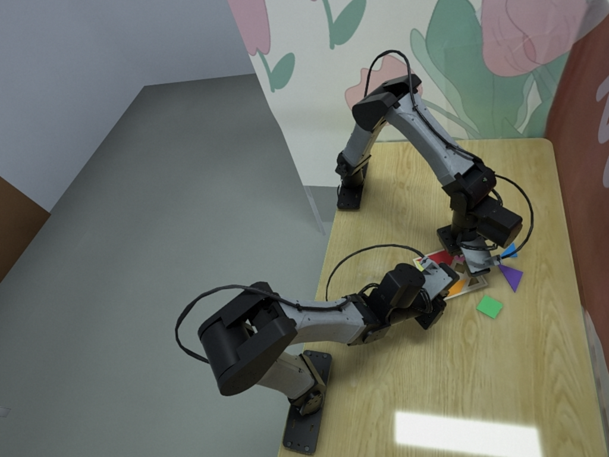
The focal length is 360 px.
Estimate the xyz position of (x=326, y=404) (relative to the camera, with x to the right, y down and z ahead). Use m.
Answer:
(0.047, 0.382, 0.780)

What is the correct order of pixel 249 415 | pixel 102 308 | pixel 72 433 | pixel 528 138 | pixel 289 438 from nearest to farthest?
pixel 289 438 < pixel 528 138 < pixel 249 415 < pixel 72 433 < pixel 102 308

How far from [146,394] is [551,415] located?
1.65 metres

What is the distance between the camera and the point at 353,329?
0.58 metres

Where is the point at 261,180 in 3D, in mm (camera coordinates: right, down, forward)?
(-279, -318, 2352)

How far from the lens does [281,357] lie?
1.877 ft

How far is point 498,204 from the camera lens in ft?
2.25

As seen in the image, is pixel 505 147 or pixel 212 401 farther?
pixel 212 401

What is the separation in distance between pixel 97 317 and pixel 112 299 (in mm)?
118

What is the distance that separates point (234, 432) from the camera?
1.50 meters

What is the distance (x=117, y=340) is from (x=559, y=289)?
6.507ft

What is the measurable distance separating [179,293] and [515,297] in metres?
1.68

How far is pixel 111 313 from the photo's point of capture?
203.3 cm

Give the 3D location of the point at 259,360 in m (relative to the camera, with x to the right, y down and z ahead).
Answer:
(-0.057, 0.165, 0.448)

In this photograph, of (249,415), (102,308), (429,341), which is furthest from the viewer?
(102,308)

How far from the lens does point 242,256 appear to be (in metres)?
2.03

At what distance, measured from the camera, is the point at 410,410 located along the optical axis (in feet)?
2.40

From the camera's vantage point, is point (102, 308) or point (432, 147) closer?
point (432, 147)

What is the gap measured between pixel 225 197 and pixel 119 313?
91.5 centimetres

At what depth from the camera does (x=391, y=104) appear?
0.65 m

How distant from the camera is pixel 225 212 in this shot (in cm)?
226.5

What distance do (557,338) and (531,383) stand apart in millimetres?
112

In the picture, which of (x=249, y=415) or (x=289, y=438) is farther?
(x=249, y=415)
